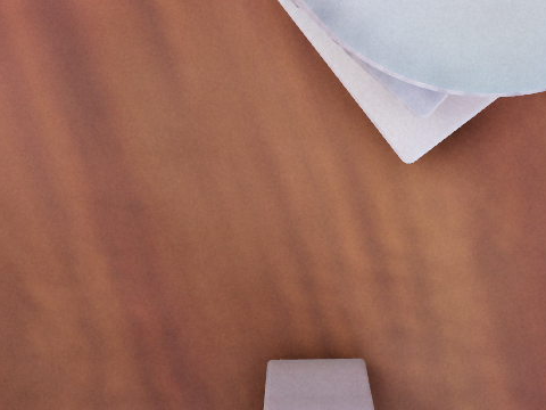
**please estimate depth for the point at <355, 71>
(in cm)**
Roughly 8.8 cm.

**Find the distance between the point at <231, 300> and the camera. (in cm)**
Around 11.2 cm.

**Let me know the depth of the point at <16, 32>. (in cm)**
Maybe 10.3 cm.

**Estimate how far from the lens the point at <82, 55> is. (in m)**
I'd say 0.103 m.

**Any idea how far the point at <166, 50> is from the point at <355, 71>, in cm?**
Estimated: 2.8 cm.

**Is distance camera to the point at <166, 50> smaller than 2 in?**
No.

